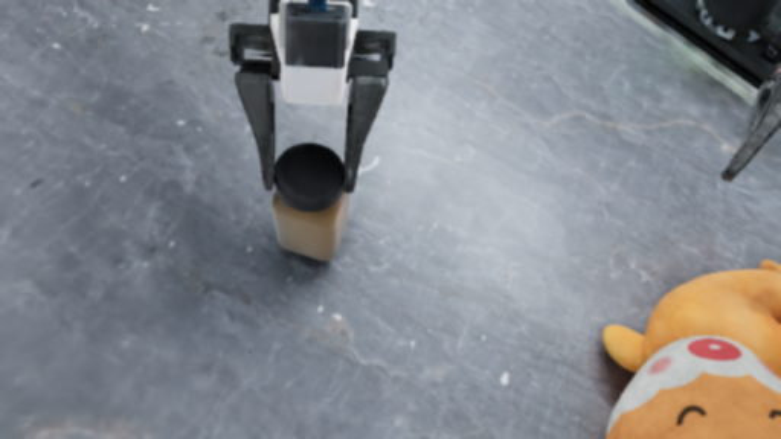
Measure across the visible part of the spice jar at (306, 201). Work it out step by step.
Actual size ≈ 5.6 cm
Edge pixels: (271, 201), (349, 201)
Size in pixels = 349 - 271 = 78 px
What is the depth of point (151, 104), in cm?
63.3
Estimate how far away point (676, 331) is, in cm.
51.4
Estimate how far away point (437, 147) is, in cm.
64.2
